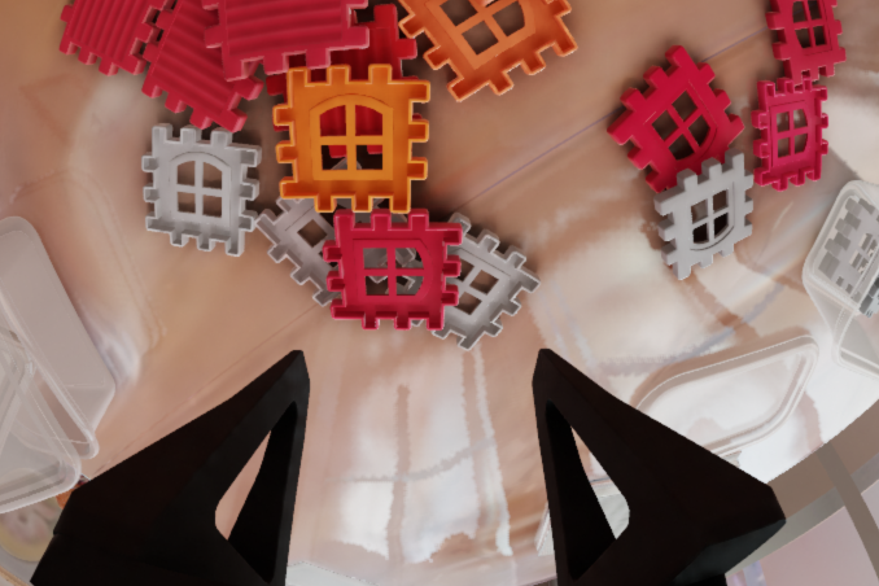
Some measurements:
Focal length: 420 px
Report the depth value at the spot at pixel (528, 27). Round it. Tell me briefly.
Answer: Maybe 5 inches.
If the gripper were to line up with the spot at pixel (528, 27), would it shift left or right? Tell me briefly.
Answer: Hmm, right.
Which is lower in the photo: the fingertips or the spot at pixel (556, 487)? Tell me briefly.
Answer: The spot at pixel (556, 487) is lower in the photo.
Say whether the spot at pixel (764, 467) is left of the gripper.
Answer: nope
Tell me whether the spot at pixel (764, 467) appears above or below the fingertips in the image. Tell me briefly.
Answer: In the image, the spot at pixel (764, 467) is below the fingertips.
